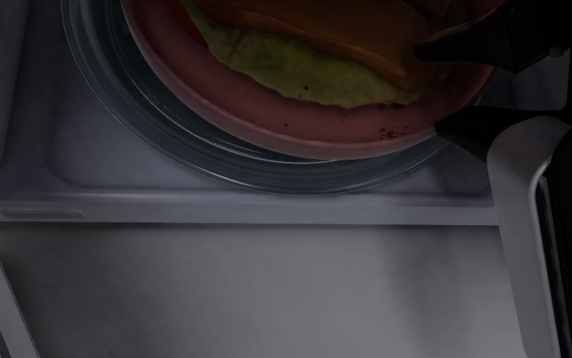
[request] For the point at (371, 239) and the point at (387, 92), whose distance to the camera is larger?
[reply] the point at (371, 239)
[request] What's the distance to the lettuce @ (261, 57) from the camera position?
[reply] 26.7cm
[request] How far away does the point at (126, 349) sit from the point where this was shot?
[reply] 27.6cm
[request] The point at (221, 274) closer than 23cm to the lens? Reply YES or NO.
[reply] NO
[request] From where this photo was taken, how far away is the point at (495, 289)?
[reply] 32.3cm
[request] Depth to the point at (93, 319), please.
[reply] 27.9cm
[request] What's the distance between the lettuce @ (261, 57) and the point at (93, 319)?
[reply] 15.8cm
